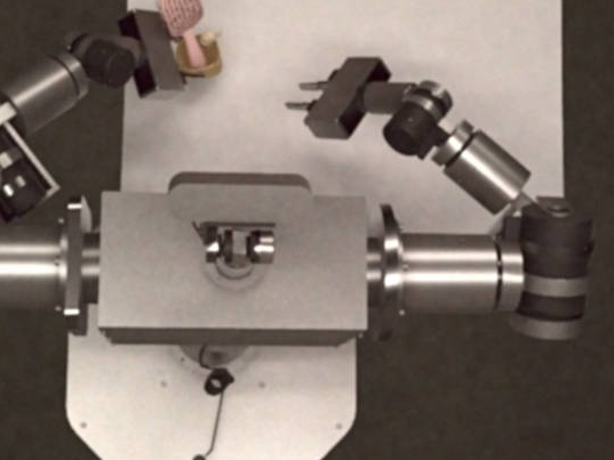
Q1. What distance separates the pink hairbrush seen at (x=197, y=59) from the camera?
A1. 2.23 metres

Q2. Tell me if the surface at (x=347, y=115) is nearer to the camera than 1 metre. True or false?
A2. false

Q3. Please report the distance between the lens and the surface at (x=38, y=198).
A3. 1.83 metres

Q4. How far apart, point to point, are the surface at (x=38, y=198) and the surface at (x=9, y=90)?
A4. 0.17 metres

